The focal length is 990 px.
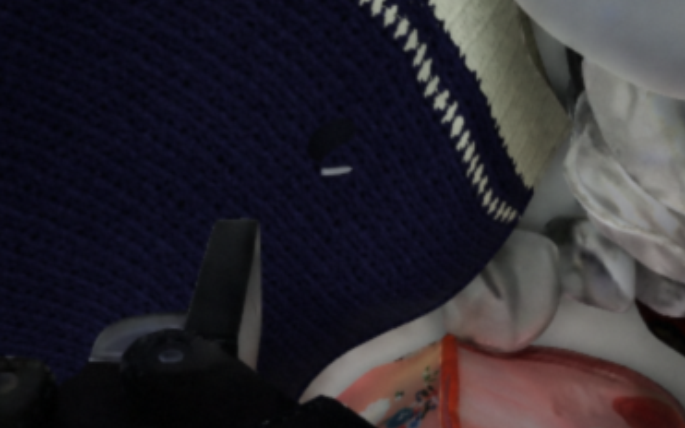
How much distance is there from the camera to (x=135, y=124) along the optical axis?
494mm

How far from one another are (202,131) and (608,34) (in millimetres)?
223

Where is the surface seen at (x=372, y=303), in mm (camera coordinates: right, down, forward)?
(16, 48, 532)

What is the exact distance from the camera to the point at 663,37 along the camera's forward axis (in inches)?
12.65

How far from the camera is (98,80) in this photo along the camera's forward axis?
0.48 meters

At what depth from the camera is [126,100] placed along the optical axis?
0.49 metres

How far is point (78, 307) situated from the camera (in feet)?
1.65

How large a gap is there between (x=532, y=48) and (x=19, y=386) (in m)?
0.45

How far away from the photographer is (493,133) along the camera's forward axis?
489 mm

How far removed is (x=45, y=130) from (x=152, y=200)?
6.3cm

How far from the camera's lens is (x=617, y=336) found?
0.64 meters

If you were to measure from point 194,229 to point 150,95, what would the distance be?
2.81 inches

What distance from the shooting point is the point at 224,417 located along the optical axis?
0.10 meters

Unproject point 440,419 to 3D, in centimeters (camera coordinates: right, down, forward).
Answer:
(5.1, 10.7, 52.2)

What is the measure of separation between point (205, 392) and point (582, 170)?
16.65 inches

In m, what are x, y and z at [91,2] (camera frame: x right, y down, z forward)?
(-0.119, -0.100, 0.460)

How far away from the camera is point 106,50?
0.47 m
